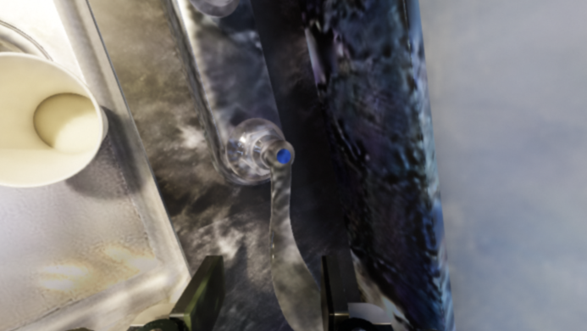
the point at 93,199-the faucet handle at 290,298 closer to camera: The faucet handle at 290,298
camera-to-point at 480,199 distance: 15.8 cm
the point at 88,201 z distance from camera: 30.3 cm
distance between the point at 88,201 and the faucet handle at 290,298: 26.3 cm
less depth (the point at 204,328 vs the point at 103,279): The point at 204,328
